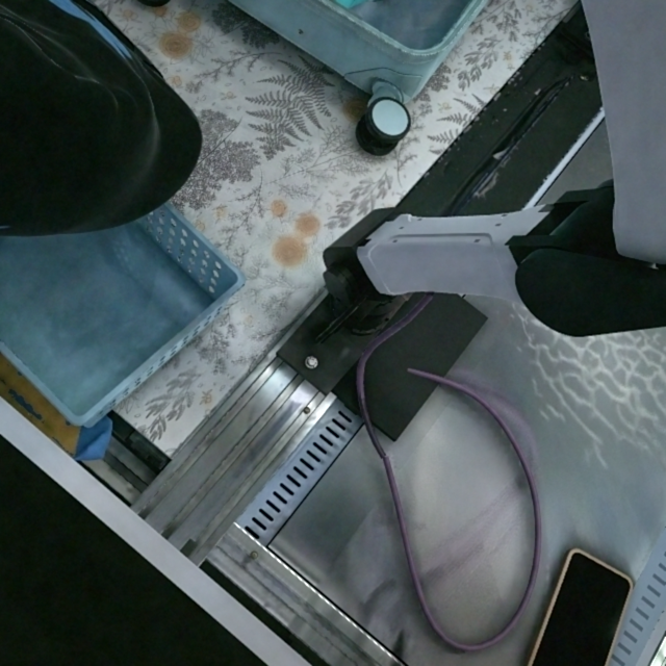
Prompt: What distance is the phone near <565, 621> from the camera at? I need it in millimeters.
Response: ~721 mm

Prompt: If I'm looking through this camera, how far away is the spot at <604, 298>? I need it in millimeters.
Response: ~417 mm

Prompt: Estimate how far from the lens the spot at <362, 379> is. I need it in millimeters.
Response: ~751 mm

Prompt: How far back from the lens is the spot at <634, 573>? I need it in millimeters.
Response: ~761 mm

